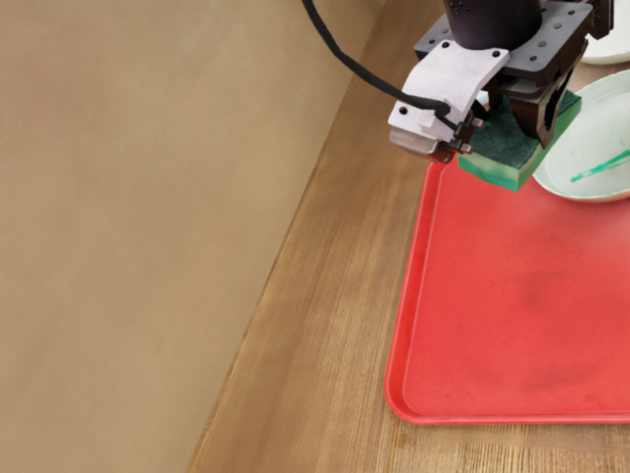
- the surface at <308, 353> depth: 68.8 centimetres
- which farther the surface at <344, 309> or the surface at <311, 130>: the surface at <311, 130>
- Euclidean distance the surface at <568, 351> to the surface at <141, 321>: 44.6 centimetres
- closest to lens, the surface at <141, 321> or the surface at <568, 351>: the surface at <568, 351>
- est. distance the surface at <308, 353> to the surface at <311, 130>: 45.1 centimetres
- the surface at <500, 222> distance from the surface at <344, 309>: 21.2 centimetres
